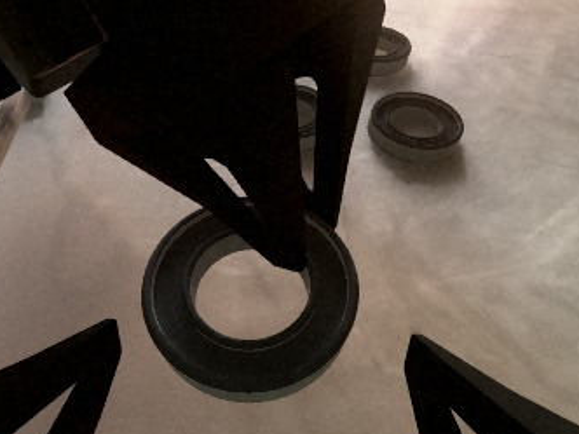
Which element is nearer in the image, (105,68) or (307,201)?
(105,68)

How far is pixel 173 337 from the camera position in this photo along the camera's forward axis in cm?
11.2

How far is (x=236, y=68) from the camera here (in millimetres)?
62

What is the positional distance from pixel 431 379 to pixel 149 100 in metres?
0.094

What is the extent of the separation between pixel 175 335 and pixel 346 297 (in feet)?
0.190

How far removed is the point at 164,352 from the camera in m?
0.103

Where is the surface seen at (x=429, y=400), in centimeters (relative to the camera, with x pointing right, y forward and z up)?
(3.7, 9.9, -4.9)

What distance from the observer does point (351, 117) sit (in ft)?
0.357

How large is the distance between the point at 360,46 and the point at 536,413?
0.288 feet

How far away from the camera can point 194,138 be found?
74mm

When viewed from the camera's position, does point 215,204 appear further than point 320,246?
No

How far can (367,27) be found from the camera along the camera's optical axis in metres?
0.094

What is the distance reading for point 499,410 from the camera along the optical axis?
71mm

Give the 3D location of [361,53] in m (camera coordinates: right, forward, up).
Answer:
(0.018, 0.097, 0.043)

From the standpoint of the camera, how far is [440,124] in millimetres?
313

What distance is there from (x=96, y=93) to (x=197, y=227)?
0.215 feet

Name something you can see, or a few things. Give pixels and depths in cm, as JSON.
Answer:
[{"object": "black ring", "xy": [279, 365], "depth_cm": 10.9}]

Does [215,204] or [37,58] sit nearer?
[37,58]
